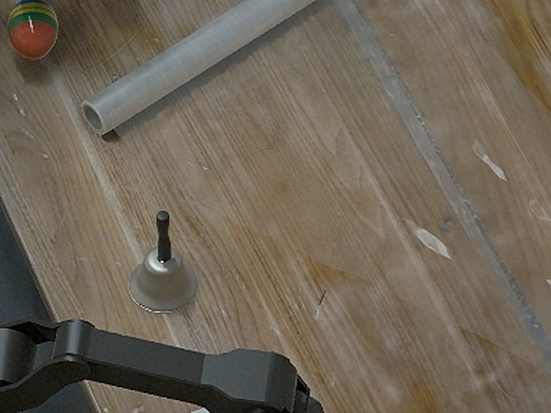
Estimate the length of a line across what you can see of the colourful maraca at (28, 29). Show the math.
True size: about 5.5 cm
Edge pixels: (7, 29), (57, 29)
Size in pixels = 57 - 7 = 50 px
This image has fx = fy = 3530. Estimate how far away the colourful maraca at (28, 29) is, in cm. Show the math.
Distance = focal length * true size / size in pixels = 3530 * 5.5 / 50 = 388.3 cm
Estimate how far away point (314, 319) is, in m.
3.84
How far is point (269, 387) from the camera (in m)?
3.33
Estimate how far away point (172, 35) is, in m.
4.06
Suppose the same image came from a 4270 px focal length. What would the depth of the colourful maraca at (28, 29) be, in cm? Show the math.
Distance = focal length * true size / size in pixels = 4270 * 5.5 / 50 = 469.7 cm
